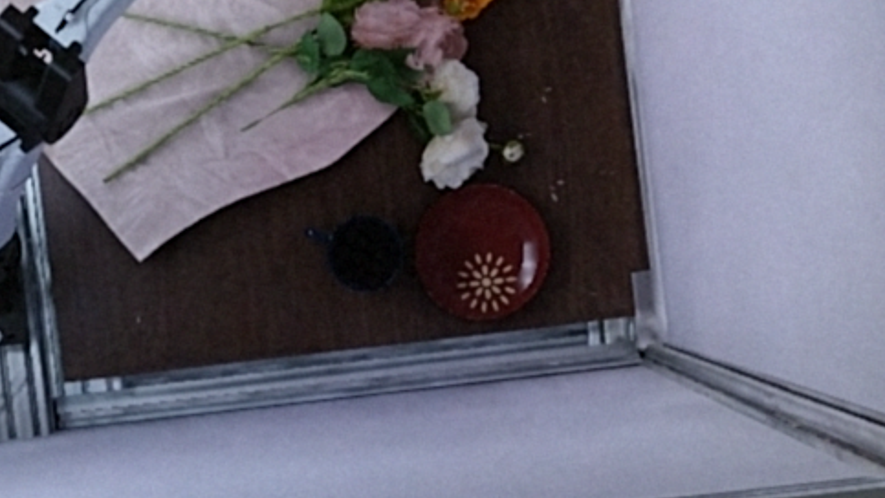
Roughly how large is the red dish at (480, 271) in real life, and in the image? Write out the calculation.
True size ≈ 15.7 cm
Edges: (414, 251), (549, 251)
Size in the image = 549 − 414 = 135 px
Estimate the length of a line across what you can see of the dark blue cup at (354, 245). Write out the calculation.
True size ≈ 8.9 cm
Edges: (348, 217), (366, 292)
Size in the image = √((366 − 348)² + (292 − 217)²) = 77 px
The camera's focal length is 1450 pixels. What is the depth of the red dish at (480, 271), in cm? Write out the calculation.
Distance = focal length × true size / size in the image = 1450 × 15.7 / 135 = 168.6 cm
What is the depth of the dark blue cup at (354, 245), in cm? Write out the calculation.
Distance = focal length × true size / size in the image = 1450 × 8.9 / 77 = 167.6 cm
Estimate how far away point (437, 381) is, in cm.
175.2
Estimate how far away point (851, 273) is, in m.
0.949
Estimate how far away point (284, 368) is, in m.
1.768
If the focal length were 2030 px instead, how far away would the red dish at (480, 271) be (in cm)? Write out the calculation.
Distance = focal length × true size / size in the image = 2030 × 15.7 / 135 = 236.1 cm
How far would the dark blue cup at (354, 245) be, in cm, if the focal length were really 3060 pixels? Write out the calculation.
Distance = focal length × true size / size in the image = 3060 × 8.9 / 77 = 353.7 cm
